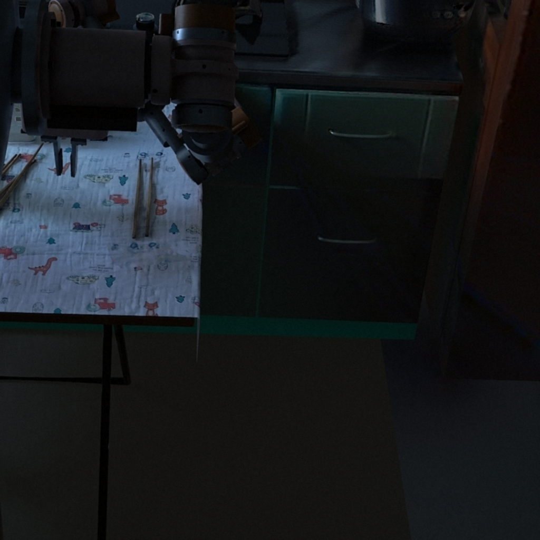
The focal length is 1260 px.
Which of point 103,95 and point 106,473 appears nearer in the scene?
point 103,95

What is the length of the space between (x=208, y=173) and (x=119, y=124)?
38.0 centimetres

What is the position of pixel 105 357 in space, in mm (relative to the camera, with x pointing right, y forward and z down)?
(-334, 2562, 177)

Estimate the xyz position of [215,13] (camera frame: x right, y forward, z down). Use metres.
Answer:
(-0.065, 1.514, -0.307)

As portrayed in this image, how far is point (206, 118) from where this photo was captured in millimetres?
1513

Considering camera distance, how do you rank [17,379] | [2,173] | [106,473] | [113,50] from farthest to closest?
[17,379], [106,473], [2,173], [113,50]

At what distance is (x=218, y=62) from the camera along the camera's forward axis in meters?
1.51

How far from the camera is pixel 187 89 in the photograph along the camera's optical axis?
151.3 cm

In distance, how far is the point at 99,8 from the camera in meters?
2.00

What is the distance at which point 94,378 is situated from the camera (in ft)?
9.87

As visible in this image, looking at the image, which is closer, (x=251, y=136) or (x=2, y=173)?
(x=251, y=136)

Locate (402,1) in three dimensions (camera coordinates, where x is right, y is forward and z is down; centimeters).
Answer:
(28.7, 273.0, -58.1)

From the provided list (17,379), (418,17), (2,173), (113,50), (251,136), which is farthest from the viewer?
(17,379)

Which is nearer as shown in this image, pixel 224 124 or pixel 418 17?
pixel 224 124

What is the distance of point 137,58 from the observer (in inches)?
58.93

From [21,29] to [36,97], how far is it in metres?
0.10

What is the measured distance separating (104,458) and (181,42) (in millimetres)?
1262

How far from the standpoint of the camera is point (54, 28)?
4.973 ft

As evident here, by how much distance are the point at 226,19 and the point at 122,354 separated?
1.28 m

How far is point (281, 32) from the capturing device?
2.80 metres

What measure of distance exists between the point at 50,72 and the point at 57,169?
676mm

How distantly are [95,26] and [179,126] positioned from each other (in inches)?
20.30

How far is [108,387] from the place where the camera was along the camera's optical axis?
2.57m
